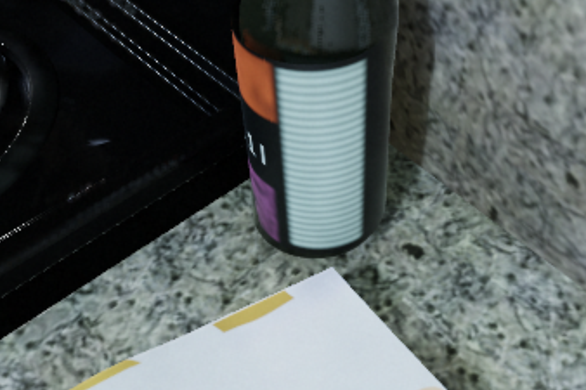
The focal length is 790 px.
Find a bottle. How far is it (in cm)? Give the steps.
Pixel: (293, 63)
Edge pixels: (235, 66), (393, 66)
Apparent size = 393 - 235 = 158 px
Actual size ≈ 8.2 cm
Distance = focal length × actual size / apparent size = 790 × 8.2 / 158 = 41.0 cm
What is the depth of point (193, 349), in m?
0.40
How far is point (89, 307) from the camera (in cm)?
48.6
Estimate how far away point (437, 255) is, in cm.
49.9
